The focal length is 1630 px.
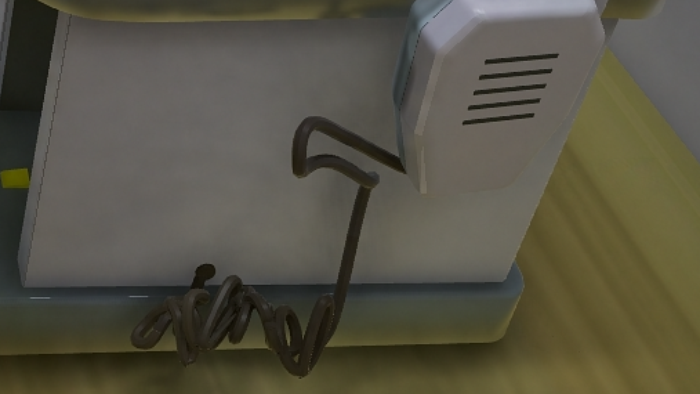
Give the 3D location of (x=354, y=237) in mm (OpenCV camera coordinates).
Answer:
(1, 10, 392)

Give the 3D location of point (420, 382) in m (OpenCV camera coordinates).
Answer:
(0.019, 0.049, 0.432)

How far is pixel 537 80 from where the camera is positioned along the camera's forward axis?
0.344m

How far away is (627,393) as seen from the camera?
1.473ft

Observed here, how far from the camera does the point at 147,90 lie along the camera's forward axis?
363 millimetres

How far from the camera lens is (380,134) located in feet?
1.284

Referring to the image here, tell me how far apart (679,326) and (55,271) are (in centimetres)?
18.8

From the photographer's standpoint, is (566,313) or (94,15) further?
(566,313)

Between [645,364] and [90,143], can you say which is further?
[645,364]

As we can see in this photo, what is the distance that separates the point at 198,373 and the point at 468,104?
0.117 m

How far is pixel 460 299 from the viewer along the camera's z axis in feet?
1.424

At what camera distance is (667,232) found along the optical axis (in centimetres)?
50.9

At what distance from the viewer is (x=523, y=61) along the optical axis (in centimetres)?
33.8

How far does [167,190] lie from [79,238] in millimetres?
25

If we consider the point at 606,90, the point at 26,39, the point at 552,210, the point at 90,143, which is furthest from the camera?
the point at 606,90

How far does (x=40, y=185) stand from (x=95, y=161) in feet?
0.046

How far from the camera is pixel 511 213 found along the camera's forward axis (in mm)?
423

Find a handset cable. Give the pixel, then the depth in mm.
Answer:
[191, 329], 383 mm

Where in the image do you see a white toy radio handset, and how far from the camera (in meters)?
[467,89], 0.336 meters
